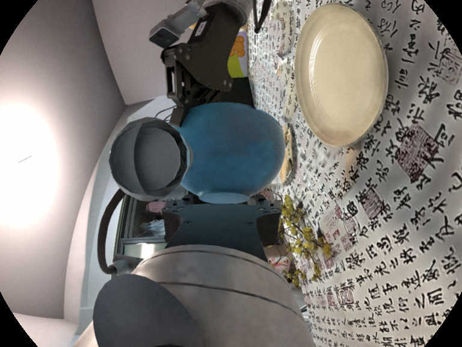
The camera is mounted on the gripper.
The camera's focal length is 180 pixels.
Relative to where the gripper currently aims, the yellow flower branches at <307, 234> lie 154 mm to the right and 95 mm down.
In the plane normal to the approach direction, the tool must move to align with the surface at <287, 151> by 143 mm to the right and 63 mm up.
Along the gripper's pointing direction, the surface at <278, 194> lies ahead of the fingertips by 374 mm.
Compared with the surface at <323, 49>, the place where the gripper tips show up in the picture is lower.
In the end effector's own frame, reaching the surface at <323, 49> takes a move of 149 mm to the right, 219 mm up and 28 mm forward.
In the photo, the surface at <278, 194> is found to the right of the gripper.
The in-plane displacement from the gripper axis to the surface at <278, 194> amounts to 163 mm to the right and 73 mm down.
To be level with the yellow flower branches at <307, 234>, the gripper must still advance 107 mm.
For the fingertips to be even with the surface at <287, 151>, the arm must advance 228 mm.
